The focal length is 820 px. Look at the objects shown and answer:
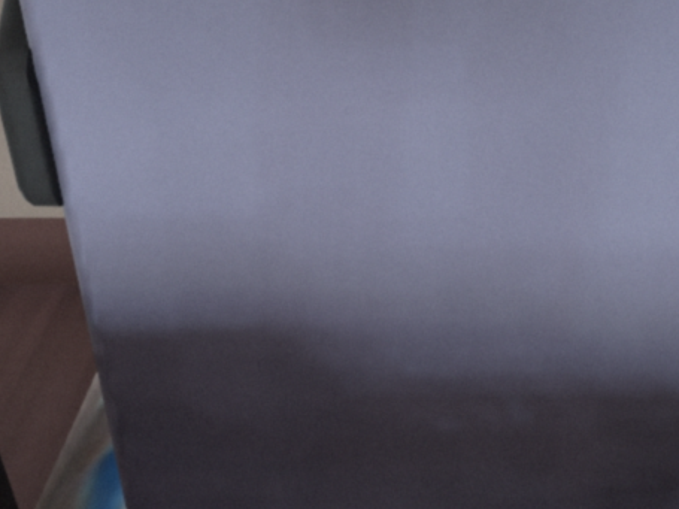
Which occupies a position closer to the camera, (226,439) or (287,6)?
(287,6)

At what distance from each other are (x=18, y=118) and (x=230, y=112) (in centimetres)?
1.8

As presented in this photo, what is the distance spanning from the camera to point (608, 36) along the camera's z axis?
0.065 meters

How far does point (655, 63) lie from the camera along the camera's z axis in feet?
0.215

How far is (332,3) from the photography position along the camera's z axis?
65 mm

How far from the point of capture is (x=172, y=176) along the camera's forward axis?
0.242 ft

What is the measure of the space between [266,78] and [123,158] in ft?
0.050

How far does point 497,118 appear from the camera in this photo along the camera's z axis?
0.226ft

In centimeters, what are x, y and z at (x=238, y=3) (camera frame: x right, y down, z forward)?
(-0.8, -2.0, 6.5)

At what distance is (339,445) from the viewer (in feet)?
0.298

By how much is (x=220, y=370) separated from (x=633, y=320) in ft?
0.137

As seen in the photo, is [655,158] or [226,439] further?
[226,439]

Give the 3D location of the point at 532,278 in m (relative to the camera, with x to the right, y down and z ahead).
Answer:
(0.018, 0.002, 0.078)

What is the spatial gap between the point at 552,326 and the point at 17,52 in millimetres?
55

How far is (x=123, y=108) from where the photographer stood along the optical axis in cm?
7.1

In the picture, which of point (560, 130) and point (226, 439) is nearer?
point (560, 130)

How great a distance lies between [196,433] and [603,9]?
0.196ft

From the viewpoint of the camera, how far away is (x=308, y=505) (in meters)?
0.096

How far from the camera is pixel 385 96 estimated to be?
0.069 m

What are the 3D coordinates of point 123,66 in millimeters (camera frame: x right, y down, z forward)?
(-18, -16, 69)
